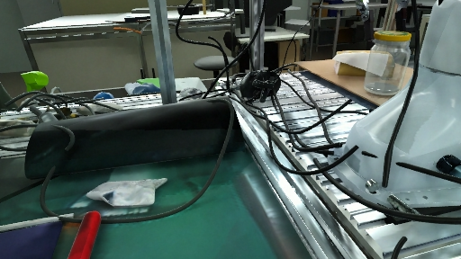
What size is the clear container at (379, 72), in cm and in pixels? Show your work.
Actual size ≈ 10.6 cm
Edge pixels: (381, 95), (391, 45)
Apparent size = √((391 - 381)² + (95 - 45)²) = 51 px
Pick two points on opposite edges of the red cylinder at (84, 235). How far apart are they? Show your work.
Actual size ≈ 2.2 cm
Edge pixels: (77, 233), (95, 239)
Apparent size = √((95 - 77)² + (239 - 233)²) = 19 px
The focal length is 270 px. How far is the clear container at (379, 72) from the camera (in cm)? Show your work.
Depth = focal length × actual size / apparent size = 270 × 10.6 / 51 = 56.1 cm
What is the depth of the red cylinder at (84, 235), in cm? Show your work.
Depth = focal length × actual size / apparent size = 270 × 2.2 / 19 = 31.3 cm
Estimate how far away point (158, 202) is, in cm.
40.8
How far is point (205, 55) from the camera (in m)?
2.22
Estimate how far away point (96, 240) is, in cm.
34.9
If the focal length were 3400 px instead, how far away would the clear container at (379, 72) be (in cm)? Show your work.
Depth = focal length × actual size / apparent size = 3400 × 10.6 / 51 = 706.7 cm
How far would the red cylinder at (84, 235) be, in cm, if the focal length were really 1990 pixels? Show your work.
Depth = focal length × actual size / apparent size = 1990 × 2.2 / 19 = 230.4 cm
